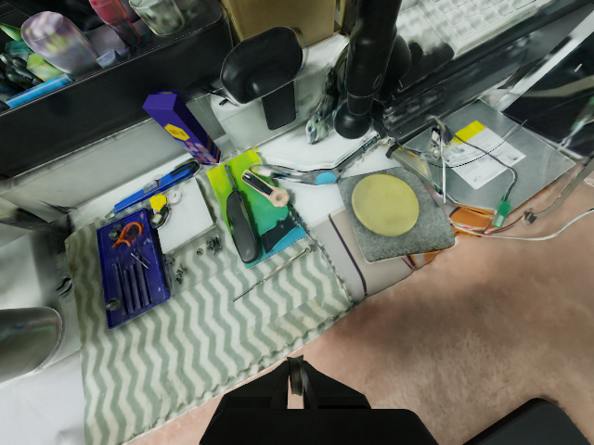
Who's farther from the camera here, the dark blue tool tray at (x=138, y=299) or the black rounded gadget at (x=248, y=73)? Return JSON.
Answer:
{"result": "dark blue tool tray"}
Is point (x=304, y=63) less than 6 in out from the lens? Return JSON.
Answer:
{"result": false}
Estimate depth: the silver optical drive at (x=524, y=146). (in inches) Roughly is fine. Return JSON.
Answer:
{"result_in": 8}
does the purple box at (x=175, y=117) sit further than 10 in away from the lens
Return JSON.
Answer:
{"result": false}
Length of the straight line joining the purple box at (x=175, y=117) and the grey white zigzag mat at (x=163, y=370) in inches? Roughly is fine. Return JSON.
Answer:
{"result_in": 10}
Distance from the black rounded gadget at (x=248, y=73) to the dark blue tool tray at (x=138, y=299) in inches? Roughly is fine. Return JSON.
Answer:
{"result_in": 10}
I need the actual distance from point (x=405, y=183) to the silver optical drive at (x=524, y=146), not the on-screen one. (in inches) Roughly is fine. Return JSON.
Answer:
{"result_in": 6}
how far apart point (x=229, y=82) and point (x=217, y=374)
(in inches) Roughly is fine. Return JSON.
Answer:
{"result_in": 11}
